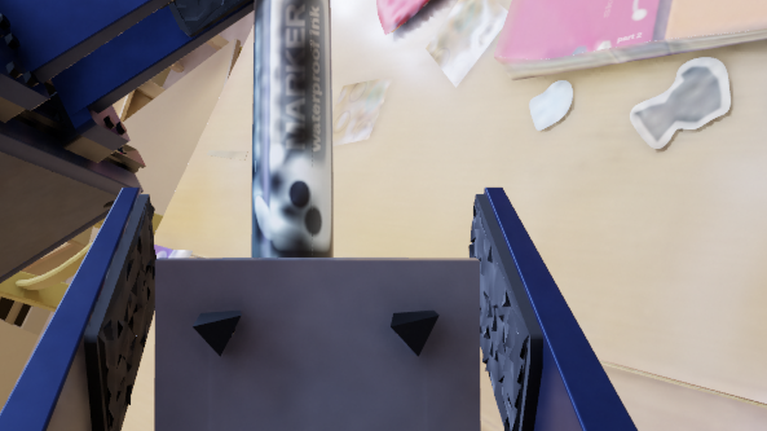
Along its own axes, the gripper should go toward the black marker pen at pixel <289, 44> by 6 millimeters to the left and 27 millimeters up.
In this image, point <154, 20> sits on the gripper's left.
In the pointing direction, the distance still to close between the jaws and the black marker pen at pixel <289, 44> is 56 millimeters.
The grey sticker at pixel <691, 99> lies at roughly 528 millimeters from the camera.
Relative to the end effector, the grey sticker at pixel <691, 99> falls on the right.
